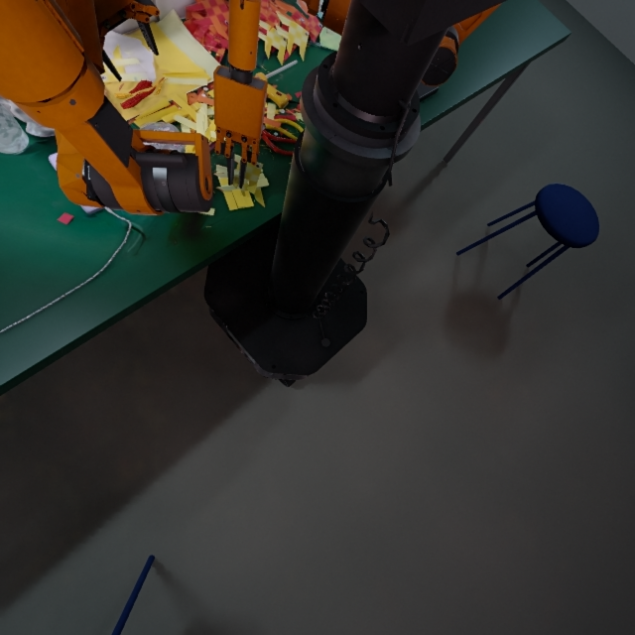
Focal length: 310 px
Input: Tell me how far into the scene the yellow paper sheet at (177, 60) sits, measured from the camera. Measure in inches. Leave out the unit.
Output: 30.5
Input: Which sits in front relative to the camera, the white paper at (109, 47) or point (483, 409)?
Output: white paper at (109, 47)
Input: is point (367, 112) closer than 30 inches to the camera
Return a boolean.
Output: true
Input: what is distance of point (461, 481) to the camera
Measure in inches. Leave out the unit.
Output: 54.5
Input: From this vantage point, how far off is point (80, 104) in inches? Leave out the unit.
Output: 8.3
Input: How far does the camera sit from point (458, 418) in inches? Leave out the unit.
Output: 57.9
